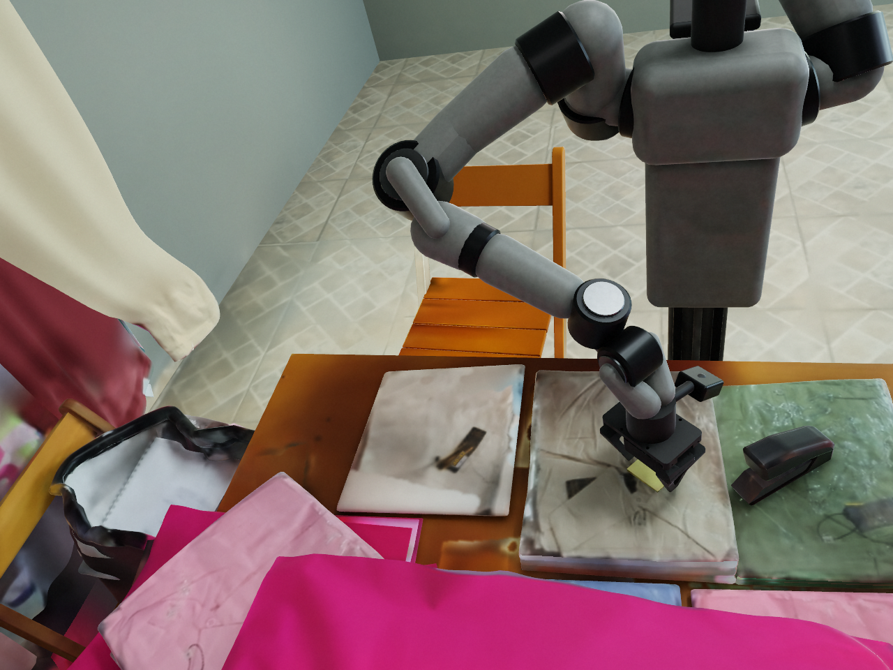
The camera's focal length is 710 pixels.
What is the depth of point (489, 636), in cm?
52.3
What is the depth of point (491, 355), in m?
1.610
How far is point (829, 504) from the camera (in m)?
0.872
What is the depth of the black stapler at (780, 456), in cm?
87.1
